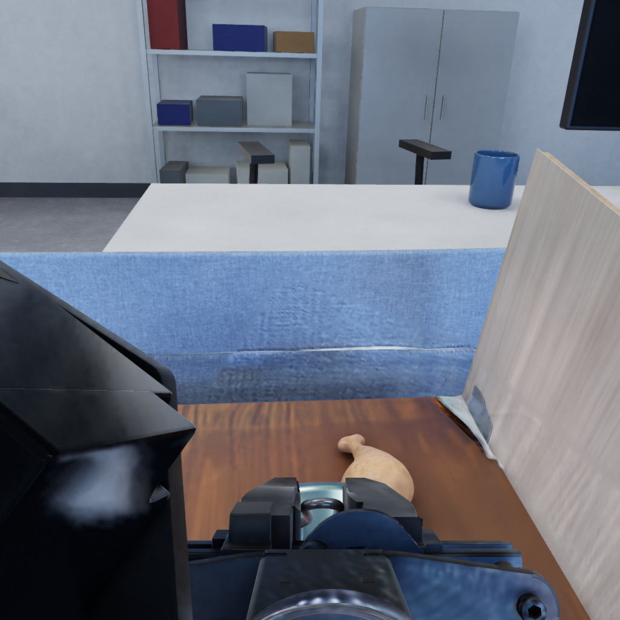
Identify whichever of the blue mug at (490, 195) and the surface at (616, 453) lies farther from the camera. blue mug at (490, 195)
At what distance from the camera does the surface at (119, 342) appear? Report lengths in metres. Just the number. 0.043
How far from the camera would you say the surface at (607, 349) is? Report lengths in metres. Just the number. 0.298
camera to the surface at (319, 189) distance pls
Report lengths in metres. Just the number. 1.165
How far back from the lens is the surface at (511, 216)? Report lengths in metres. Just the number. 1.016
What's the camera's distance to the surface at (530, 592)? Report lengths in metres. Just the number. 0.125
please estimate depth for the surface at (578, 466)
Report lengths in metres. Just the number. 0.327
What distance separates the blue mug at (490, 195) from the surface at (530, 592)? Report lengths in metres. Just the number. 0.994
